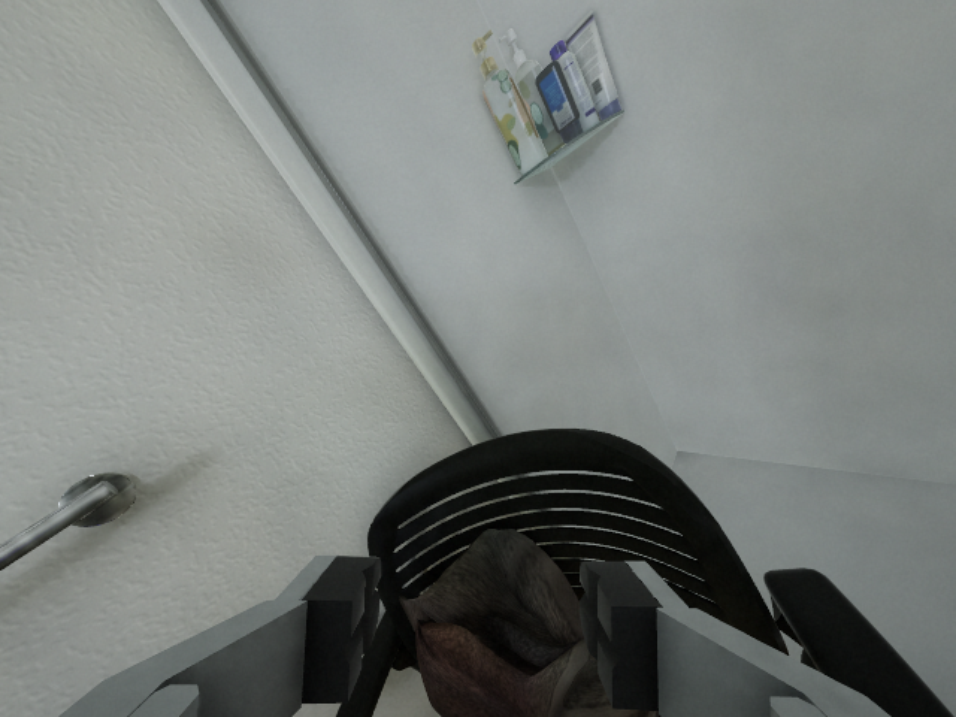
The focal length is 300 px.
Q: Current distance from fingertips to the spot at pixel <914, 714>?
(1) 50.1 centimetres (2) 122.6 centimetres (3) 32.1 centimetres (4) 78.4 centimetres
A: 3
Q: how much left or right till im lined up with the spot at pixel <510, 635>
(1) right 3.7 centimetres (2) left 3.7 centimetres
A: 1
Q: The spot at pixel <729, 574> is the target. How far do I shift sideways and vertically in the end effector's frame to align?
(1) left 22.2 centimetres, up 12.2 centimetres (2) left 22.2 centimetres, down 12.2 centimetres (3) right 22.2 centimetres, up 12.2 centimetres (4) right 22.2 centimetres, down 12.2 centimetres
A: 4
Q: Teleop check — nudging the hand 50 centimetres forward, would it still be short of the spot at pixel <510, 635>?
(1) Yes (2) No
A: 2
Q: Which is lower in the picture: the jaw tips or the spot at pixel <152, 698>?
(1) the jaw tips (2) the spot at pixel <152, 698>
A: 2
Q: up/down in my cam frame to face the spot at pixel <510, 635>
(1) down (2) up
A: 1
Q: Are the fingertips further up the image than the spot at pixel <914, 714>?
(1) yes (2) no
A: 1
